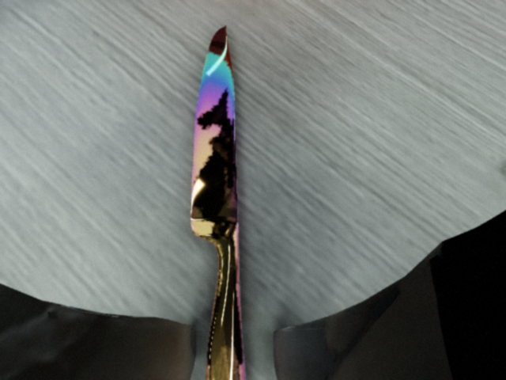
**Which do the jaws come closer to, the iridescent knife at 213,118 or the spot at 282,27?**
the iridescent knife

**What about the spot at 7,96, within 7.5 cm of the jaw tips? Reply YES or NO.**
NO

**With respect to the gripper, is the spot at 477,224 located on the left or on the right?**
right

**What's the approach-axis offset to the spot at 477,224 from the fingertips? Measure in cm.**
1.9 cm

